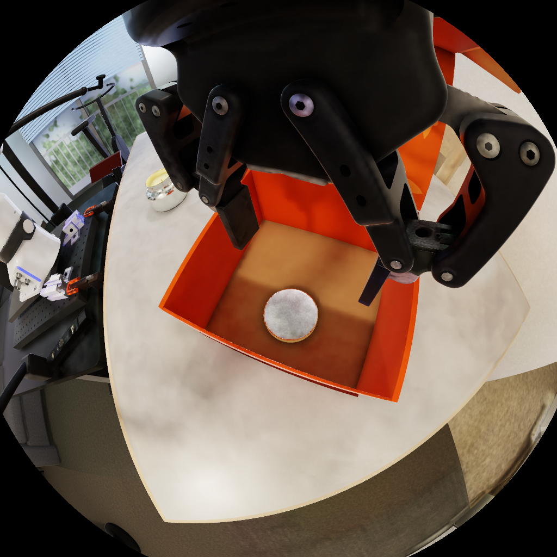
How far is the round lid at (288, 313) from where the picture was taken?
approximately 23.9 centimetres
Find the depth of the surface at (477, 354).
approximately 20.0 centimetres
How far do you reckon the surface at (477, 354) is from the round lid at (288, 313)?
approximately 29.5 centimetres
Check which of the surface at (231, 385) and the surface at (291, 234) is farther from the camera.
the surface at (291, 234)
